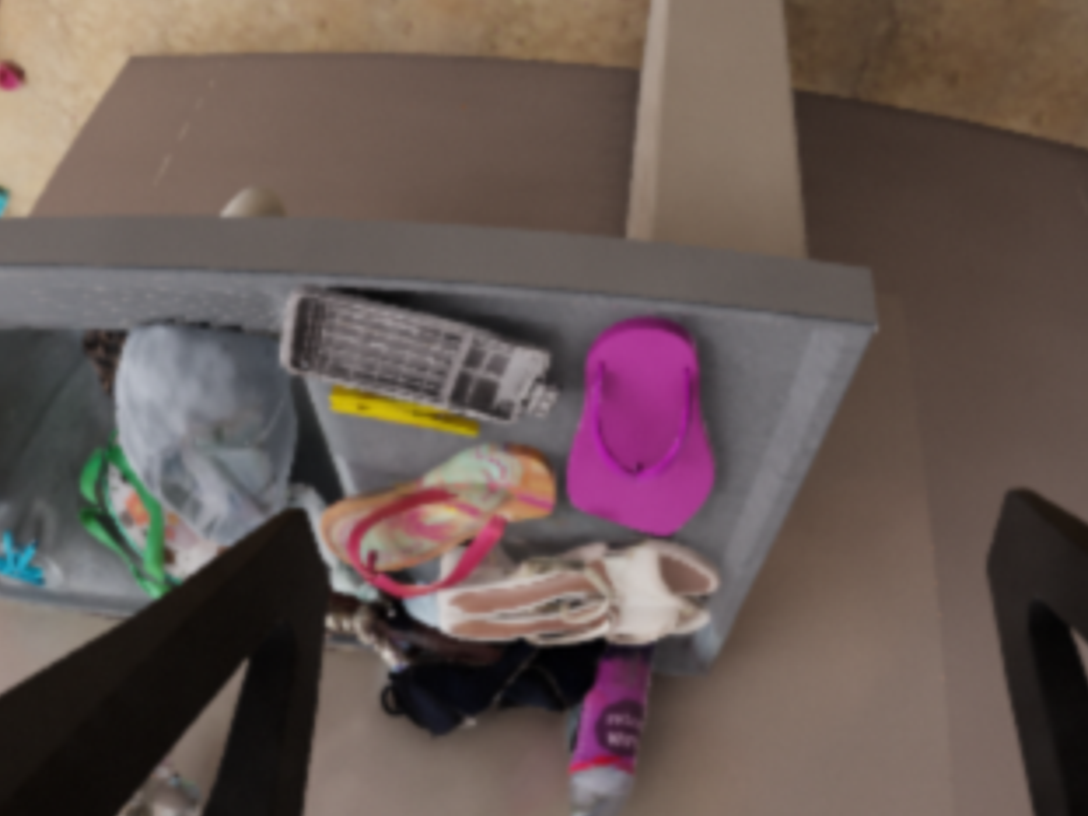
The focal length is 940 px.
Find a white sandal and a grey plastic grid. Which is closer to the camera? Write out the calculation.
White sandal: pixel (495, 586), depth ≈ 74.2 cm
Grey plastic grid: pixel (428, 351), depth ≈ 52.5 cm
Compare the depths: 52.5 < 74.2
Closer to the camera: grey plastic grid
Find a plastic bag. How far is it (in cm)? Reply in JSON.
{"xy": [211, 400], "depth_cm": 63.2}
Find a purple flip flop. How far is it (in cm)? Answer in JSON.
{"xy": [652, 415], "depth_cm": 58.0}
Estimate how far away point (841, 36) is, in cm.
138.6
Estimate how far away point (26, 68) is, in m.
1.37
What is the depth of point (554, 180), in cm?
130.6
